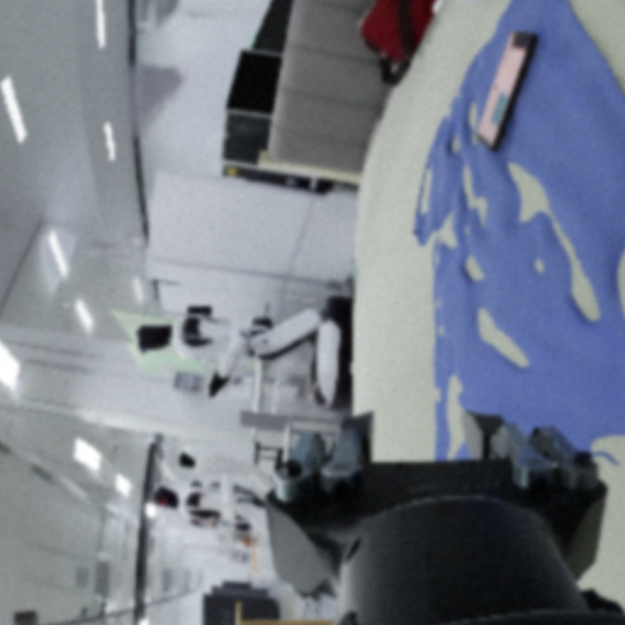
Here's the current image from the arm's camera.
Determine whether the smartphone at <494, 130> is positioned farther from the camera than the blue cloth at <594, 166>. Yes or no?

yes

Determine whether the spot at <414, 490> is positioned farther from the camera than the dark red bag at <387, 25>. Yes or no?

no

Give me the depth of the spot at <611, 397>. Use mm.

283 millimetres

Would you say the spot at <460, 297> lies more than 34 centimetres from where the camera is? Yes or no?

yes

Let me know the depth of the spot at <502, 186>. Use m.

0.510 metres

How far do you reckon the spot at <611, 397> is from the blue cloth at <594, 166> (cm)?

19.7 centimetres

